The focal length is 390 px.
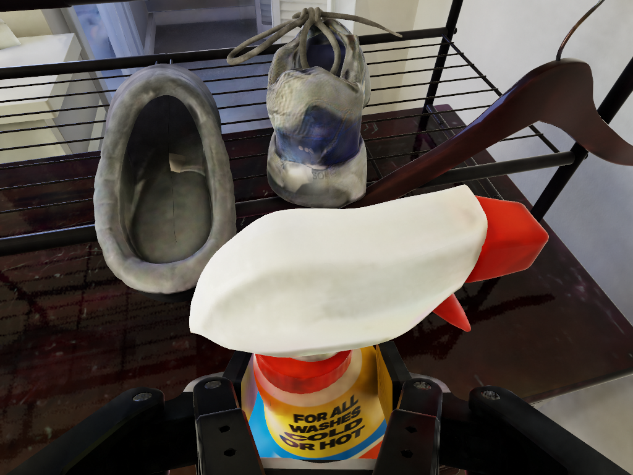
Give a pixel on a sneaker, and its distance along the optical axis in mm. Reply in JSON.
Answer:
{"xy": [313, 62], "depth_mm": 356}

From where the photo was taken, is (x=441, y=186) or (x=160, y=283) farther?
(x=441, y=186)

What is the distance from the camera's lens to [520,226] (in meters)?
0.099

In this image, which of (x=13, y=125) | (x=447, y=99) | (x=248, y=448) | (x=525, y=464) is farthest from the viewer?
(x=447, y=99)

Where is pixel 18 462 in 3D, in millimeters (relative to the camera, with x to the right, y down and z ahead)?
(-254, 192, 331)

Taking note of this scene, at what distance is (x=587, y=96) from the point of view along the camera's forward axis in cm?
30.2

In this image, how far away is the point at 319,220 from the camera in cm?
9.8

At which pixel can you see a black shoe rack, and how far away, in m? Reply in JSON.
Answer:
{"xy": [444, 46], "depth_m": 0.568}

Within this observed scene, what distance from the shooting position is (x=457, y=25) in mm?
1059

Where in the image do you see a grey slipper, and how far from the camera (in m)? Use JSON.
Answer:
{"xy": [159, 184], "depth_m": 0.308}

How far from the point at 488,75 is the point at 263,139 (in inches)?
26.28

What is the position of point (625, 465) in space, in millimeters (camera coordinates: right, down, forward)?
(593, 437, 744)

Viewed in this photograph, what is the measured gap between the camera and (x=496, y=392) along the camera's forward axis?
0.115 metres

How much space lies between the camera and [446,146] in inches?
12.31

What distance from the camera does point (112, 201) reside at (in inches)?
10.50

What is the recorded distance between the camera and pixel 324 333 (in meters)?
0.099

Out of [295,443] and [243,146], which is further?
[243,146]

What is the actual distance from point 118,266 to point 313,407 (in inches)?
6.71

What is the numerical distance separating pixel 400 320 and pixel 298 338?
2.7cm

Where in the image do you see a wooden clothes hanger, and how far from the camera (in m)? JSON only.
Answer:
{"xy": [555, 105], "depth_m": 0.297}

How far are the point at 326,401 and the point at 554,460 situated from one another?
2.75 inches
